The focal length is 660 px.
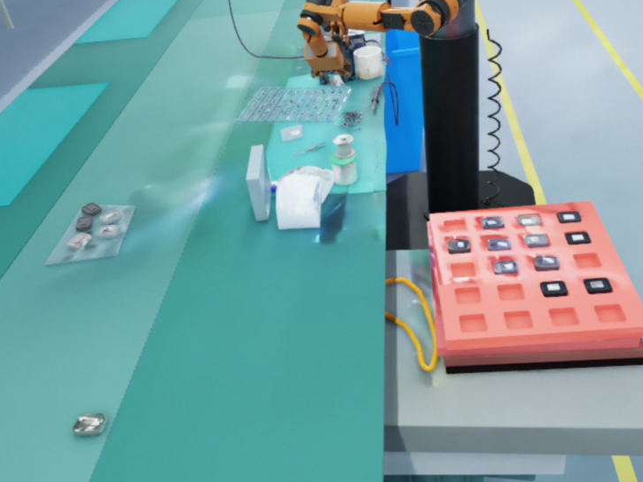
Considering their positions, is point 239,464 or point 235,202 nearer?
point 239,464

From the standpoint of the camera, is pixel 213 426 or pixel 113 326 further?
pixel 113 326

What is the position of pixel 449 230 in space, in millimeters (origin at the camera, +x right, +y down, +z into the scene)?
(292, -23, 1498)

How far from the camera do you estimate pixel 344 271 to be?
4.445 feet

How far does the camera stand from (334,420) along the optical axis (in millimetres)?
1065

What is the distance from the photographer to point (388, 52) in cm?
260.7

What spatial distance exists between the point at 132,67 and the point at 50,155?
0.63 meters

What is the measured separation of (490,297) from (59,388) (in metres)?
0.81

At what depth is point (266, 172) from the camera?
1.58m

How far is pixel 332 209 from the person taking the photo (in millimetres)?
1539

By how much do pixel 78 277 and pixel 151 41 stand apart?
1.49 m

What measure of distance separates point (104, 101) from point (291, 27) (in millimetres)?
786

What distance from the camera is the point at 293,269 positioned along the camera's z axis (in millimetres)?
1384

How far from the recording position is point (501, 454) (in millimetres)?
1224

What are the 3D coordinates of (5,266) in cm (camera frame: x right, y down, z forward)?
(-71.0, 5.6, 154.2)

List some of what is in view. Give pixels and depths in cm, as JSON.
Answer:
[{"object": "light grey slab", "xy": [490, 426], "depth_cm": 114.5}, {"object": "red tray", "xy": [503, 357], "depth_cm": 123.0}]

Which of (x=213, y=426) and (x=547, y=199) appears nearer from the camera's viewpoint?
(x=213, y=426)

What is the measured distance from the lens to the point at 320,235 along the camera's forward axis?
4.809ft
